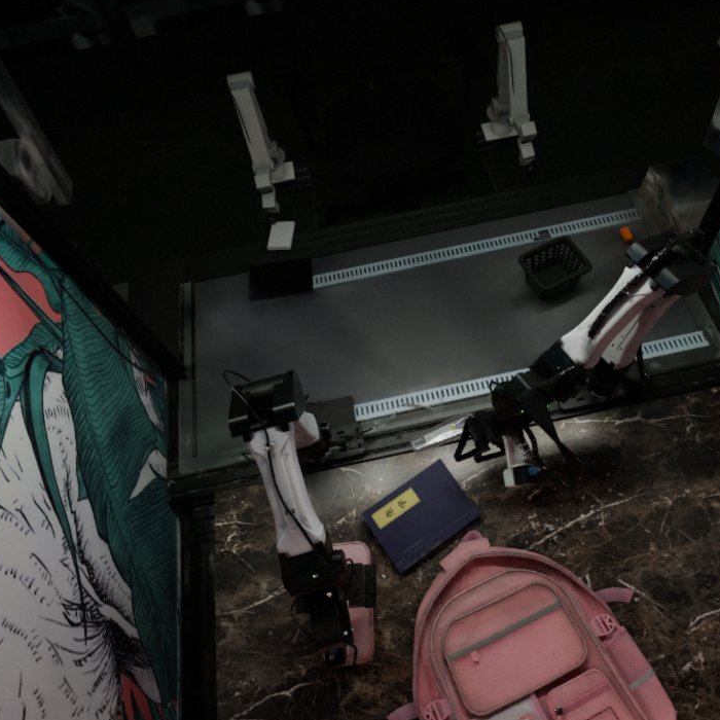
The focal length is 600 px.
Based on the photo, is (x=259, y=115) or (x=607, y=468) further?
(x=259, y=115)

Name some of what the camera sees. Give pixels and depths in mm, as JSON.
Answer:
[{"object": "pink backpack", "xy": [527, 639], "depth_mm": 988}, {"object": "purple-blue book", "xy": [422, 513], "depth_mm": 1135}, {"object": "clear plastic case", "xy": [457, 423], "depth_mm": 1223}]

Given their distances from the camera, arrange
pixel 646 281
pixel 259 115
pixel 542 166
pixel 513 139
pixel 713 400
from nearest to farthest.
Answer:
pixel 646 281
pixel 713 400
pixel 259 115
pixel 513 139
pixel 542 166

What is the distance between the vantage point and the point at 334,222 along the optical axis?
2598mm

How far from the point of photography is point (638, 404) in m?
1.194

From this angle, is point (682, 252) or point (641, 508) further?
point (641, 508)

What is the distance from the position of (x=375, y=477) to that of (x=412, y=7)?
167.6 centimetres

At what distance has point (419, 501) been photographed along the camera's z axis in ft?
3.754

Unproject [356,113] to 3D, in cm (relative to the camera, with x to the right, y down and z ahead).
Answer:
(-1.0, -90.7, 221.0)

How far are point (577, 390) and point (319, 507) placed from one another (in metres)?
0.553

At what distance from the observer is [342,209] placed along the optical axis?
251.7cm

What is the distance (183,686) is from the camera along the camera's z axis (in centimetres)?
112.9

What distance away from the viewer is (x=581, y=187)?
1.518 m

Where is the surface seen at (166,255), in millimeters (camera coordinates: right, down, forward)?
(-825, -451, 2663)

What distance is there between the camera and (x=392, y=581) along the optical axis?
111.0 cm

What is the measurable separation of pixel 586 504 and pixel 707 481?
23.5cm

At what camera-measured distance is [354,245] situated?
1531 millimetres

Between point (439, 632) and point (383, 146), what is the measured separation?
162.8 centimetres
